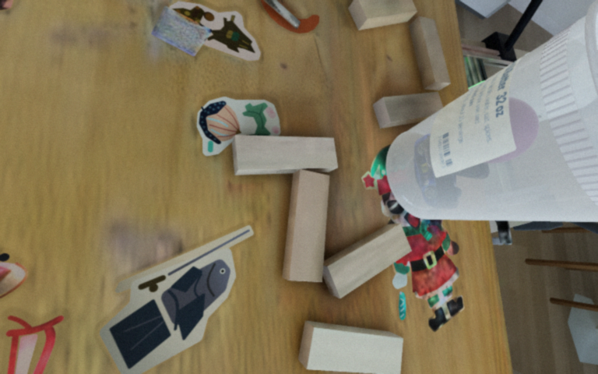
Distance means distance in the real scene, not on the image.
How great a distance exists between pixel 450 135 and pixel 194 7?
0.204m

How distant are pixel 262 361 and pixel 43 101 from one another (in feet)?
0.660

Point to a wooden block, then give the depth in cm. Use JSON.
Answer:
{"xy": [258, 161], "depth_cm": 16.8}

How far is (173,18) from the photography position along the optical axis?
178 millimetres

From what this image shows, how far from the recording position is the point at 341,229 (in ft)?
0.656

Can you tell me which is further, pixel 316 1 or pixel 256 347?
pixel 316 1

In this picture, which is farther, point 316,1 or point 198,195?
point 316,1

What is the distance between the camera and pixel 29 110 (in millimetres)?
138

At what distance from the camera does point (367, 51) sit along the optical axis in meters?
0.247

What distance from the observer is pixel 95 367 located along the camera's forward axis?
13.0 cm

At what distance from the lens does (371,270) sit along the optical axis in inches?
7.35

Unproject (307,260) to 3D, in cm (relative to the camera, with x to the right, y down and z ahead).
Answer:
(0.6, 5.0, 16.9)

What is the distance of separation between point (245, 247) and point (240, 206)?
28mm

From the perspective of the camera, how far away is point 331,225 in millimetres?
197

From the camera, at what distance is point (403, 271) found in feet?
0.709

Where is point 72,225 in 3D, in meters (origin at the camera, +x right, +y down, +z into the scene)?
(-0.123, 0.021, 0.137)

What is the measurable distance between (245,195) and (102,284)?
9.3 centimetres

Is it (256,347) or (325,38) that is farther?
(325,38)
